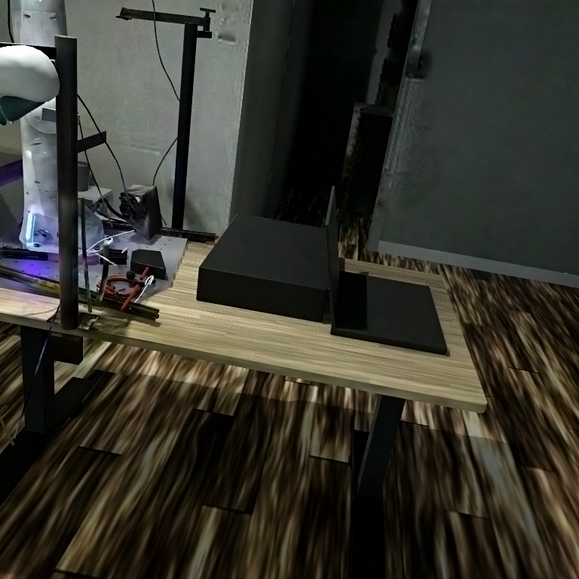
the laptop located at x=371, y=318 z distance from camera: 1.35 metres
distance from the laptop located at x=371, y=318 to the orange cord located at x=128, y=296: 0.56 metres
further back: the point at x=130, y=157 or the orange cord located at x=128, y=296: the point at x=130, y=157
